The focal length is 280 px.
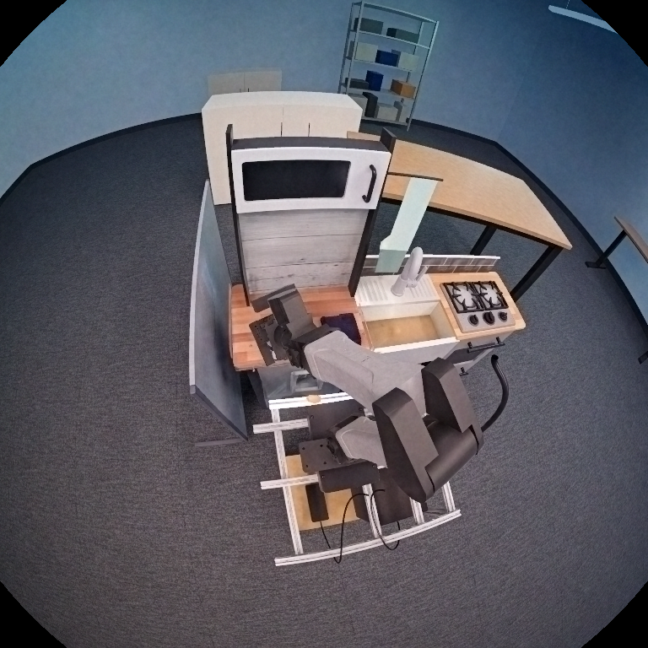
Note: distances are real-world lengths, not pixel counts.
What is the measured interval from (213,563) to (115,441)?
697 mm

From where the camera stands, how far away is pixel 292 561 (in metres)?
0.493

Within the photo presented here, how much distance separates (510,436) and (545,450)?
0.993 ft

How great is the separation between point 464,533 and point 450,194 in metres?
1.512

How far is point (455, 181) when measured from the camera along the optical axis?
3.629 ft

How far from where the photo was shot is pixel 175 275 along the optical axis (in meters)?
1.528

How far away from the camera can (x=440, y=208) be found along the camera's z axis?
3.343 feet

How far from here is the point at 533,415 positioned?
4.252 ft

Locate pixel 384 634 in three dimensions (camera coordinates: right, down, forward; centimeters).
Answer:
(25.8, 133.1, 67.0)

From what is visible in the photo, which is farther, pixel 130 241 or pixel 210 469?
pixel 130 241

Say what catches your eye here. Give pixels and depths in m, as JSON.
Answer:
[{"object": "microwave door", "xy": [339, 170], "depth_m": 0.525}, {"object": "tap spout", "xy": [414, 258], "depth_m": 0.735}]

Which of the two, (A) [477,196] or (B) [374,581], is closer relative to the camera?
(B) [374,581]

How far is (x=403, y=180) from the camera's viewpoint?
1022 mm

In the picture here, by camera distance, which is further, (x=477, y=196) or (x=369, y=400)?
(x=477, y=196)

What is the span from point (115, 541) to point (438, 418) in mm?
1427

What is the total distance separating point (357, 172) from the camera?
533 mm

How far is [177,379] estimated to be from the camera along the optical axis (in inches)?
47.63

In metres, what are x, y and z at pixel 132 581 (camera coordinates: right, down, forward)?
(-0.825, 1.113, 0.660)
